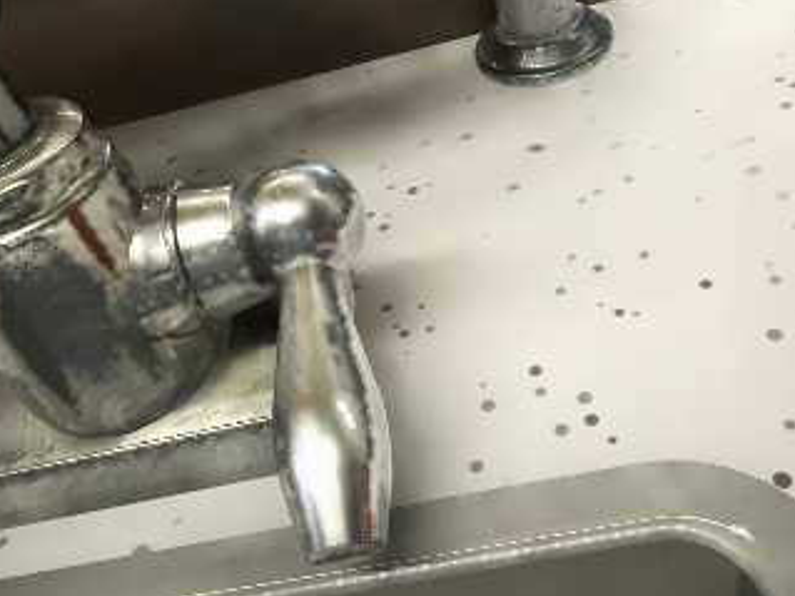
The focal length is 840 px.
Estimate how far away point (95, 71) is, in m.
0.292
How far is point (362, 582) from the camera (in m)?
0.151
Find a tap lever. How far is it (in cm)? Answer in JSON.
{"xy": [345, 522], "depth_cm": 13.2}
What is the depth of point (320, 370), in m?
0.143
